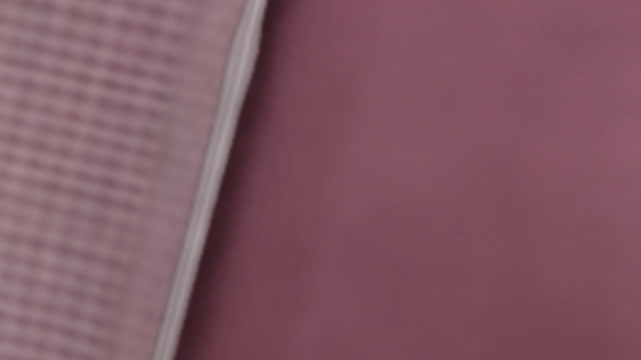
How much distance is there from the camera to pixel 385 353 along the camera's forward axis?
21.3 centimetres

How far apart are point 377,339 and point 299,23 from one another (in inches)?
1.84

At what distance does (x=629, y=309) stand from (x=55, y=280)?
0.081 metres

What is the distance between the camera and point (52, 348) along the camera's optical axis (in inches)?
8.14

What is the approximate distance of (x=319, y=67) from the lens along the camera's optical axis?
20.4 cm

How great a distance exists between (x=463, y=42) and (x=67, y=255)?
0.062m

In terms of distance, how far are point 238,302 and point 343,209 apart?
0.021 meters

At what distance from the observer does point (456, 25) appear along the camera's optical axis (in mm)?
201

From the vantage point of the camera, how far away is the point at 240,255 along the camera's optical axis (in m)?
0.212

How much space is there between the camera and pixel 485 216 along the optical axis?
207 mm

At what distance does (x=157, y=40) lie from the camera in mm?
197

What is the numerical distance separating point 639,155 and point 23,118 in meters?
0.085

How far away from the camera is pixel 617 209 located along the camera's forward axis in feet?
0.671

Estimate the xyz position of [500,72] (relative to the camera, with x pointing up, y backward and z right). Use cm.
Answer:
(1.5, -20.2, 2.5)

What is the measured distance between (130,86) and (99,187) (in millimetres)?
15

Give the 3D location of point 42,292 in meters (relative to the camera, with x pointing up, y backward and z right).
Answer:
(-0.016, -0.205, -0.038)

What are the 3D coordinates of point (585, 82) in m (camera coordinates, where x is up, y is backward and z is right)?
(0.013, -0.201, 0.037)

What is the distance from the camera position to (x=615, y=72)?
0.200 m
